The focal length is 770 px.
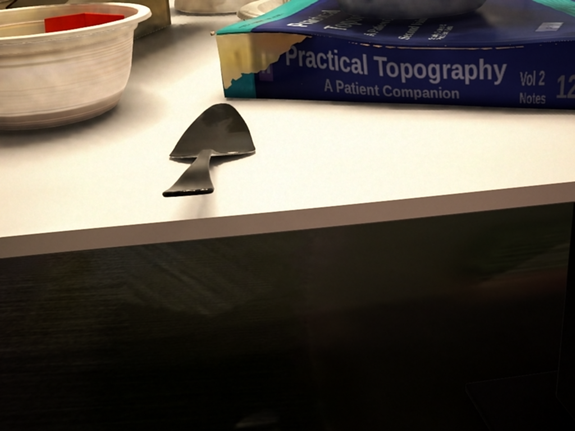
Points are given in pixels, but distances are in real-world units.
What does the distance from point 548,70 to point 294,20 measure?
18.0 cm

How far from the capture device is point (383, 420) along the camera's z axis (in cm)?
140.7

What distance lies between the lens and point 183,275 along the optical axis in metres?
1.998

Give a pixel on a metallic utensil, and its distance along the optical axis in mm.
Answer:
[202, 143], 428 mm

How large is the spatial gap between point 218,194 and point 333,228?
186.6cm

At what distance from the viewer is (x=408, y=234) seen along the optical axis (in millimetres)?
2145

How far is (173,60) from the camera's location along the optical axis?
667 mm

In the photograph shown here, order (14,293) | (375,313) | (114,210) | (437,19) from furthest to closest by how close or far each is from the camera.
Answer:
(14,293), (375,313), (437,19), (114,210)

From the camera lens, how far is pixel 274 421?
1.423 meters

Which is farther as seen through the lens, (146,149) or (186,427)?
(186,427)

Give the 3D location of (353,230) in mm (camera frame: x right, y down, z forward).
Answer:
(189, 44, 2192)

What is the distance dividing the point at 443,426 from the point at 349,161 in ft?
3.602

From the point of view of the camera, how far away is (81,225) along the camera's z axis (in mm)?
336

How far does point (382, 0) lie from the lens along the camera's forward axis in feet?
1.631

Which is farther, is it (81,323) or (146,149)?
(81,323)

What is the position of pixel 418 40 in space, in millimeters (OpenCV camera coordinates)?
(80, -107, 468)

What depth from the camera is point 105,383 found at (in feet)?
5.145

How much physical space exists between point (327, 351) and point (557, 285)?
0.609 meters
